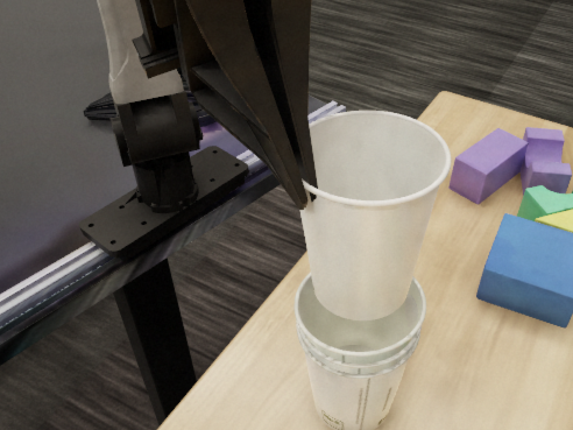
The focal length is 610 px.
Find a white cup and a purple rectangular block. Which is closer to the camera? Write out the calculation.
White cup: pixel (339, 364), depth ~ 34.9 cm
Purple rectangular block: pixel (492, 150), depth ~ 60.6 cm
Comparison: 34.9 < 60.6
Closer to the camera: white cup
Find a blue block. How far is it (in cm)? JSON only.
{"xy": [539, 254], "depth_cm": 50.4}
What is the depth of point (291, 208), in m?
2.075
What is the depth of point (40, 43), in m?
1.053
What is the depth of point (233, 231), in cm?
198.8
